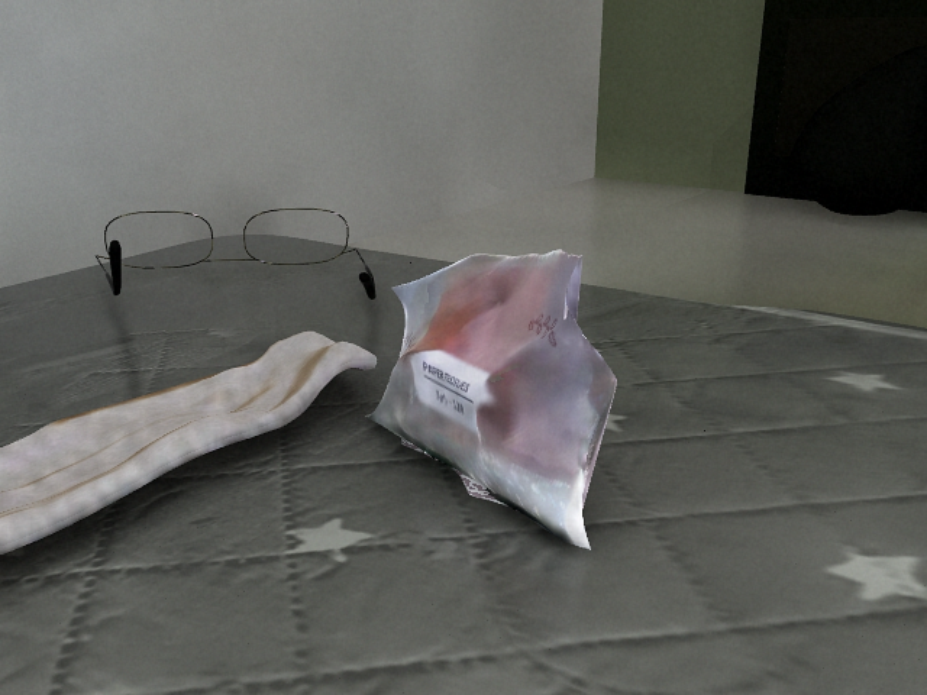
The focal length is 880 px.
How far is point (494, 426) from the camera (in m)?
0.262
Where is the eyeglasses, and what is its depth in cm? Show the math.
Pixel: (175, 233)
Edge pixels: (142, 211), (162, 267)
Span in the image = √((162 - 142)² + (267 - 211)²) = 59 px
Physical span ≈ 3.7 cm
Distance from the camera = focal length × physical span / span in the image = 880 × 3.7 / 59 = 55.2 cm
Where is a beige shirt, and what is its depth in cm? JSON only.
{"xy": [154, 424], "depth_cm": 31.2}
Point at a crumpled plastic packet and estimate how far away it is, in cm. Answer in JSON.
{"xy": [542, 400], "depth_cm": 25.4}
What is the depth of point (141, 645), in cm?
20.9
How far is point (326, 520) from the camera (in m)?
0.262
